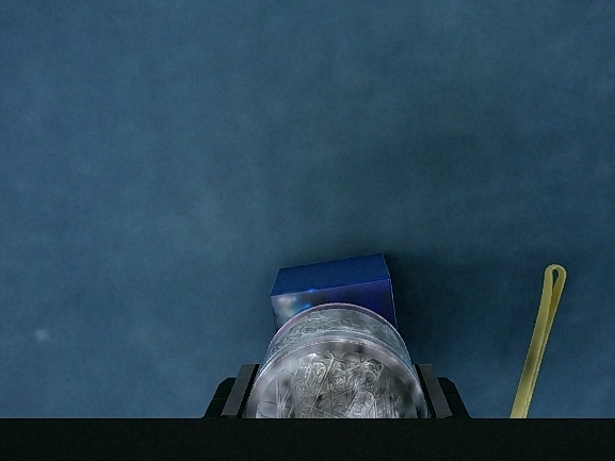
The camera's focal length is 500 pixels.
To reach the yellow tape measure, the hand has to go right.
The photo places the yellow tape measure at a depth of 22.1 centimeters.
